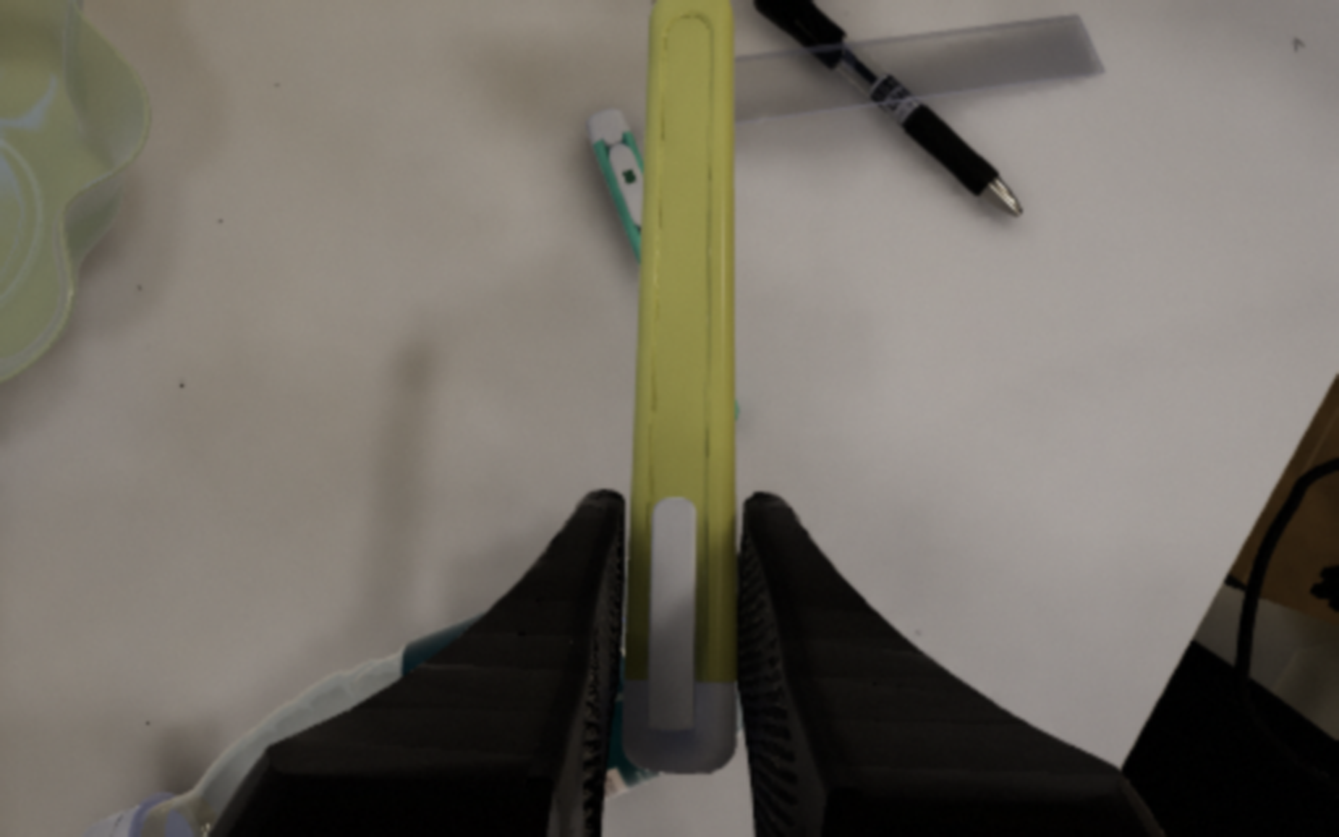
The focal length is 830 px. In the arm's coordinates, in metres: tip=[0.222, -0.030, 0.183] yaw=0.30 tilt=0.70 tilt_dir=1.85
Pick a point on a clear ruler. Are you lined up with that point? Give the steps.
Clear ruler: at (1023, 51)
Going straight down, the gripper lands at: (669, 584)
Offset right in the picture: about 0.134 m
Offset up in the picture: about 0.208 m
Picture right, in the arm's axes = (cos(yaw), sin(yaw)) = (cos(0.30), sin(0.30)) = (0.955, 0.296)
Picture up, in the arm's axes = (-sin(yaw), cos(yaw)) = (-0.296, 0.955)
Move = offset right * picture right + offset up * picture up = 0.134 * (0.955, 0.296) + 0.208 * (-0.296, 0.955) = (0.066, 0.238) m
Target = tip + move = (0.222, -0.030) + (0.066, 0.238) = (0.288, 0.208) m
Distance to move = sqrt(0.066^2 + 0.238^2) = 0.247 m
Lined up (within 0.02 m)? 0.247 >= 0.02, so no
